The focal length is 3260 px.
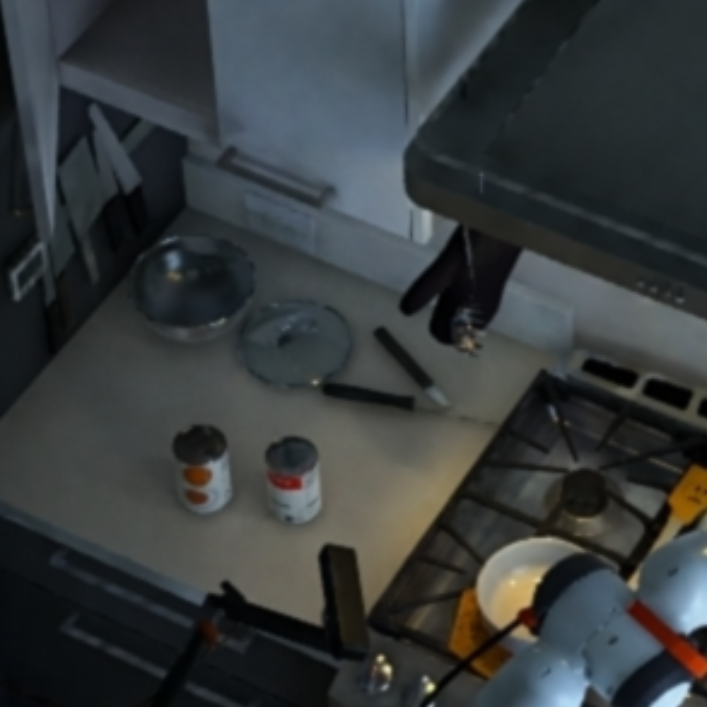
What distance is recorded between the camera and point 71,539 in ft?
15.471

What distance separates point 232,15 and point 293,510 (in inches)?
31.10

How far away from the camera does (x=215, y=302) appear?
4.987 metres

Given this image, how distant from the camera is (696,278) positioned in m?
3.881

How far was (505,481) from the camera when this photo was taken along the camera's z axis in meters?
4.761

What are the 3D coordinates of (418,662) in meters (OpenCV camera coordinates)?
(0.090, 0.423, 4.484)

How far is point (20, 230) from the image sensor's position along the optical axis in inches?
184.58

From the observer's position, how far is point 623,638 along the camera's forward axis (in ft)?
12.231

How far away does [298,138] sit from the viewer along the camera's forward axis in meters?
4.349

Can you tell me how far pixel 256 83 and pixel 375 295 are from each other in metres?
0.740

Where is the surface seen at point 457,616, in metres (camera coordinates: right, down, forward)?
(0.146, 0.370, 4.602)

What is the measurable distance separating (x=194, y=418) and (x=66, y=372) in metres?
0.218

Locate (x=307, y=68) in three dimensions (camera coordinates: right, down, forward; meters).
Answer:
(-0.060, -0.371, 4.237)

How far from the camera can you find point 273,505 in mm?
4681

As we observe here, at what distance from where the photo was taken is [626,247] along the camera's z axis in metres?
3.921
